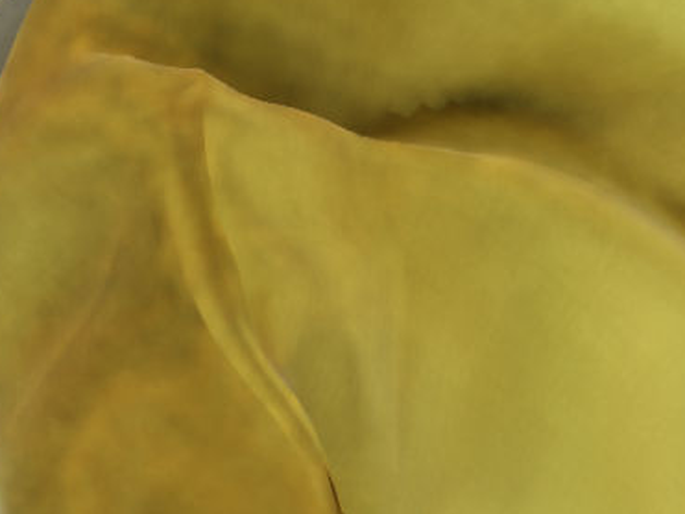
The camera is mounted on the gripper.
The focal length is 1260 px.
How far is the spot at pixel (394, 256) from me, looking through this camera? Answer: around 17.3 cm
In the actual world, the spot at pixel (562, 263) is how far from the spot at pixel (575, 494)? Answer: around 3.9 cm
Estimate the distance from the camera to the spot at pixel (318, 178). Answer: around 16.8 cm
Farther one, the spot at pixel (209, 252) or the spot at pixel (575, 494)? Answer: the spot at pixel (575, 494)
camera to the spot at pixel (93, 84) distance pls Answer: around 17.5 cm
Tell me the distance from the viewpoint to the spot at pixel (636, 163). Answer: around 24.1 cm
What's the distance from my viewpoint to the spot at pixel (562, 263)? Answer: around 19.6 cm
